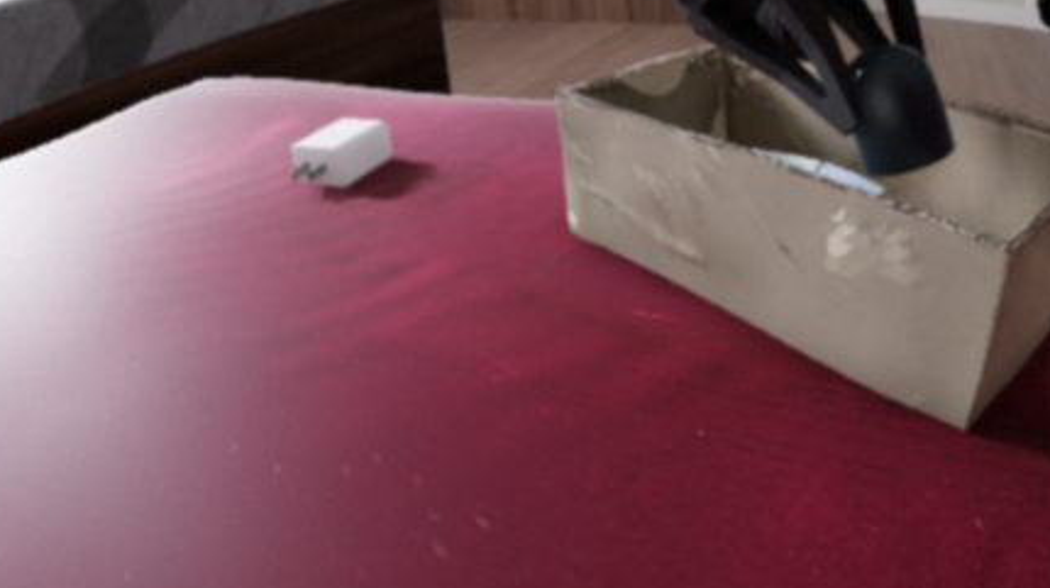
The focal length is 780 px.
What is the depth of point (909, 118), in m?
0.24
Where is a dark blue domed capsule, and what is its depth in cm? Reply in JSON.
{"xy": [914, 118], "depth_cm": 23.9}
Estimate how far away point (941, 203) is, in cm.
31.2
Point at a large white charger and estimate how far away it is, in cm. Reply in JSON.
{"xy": [333, 162], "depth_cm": 44.2}
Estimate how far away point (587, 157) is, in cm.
33.8
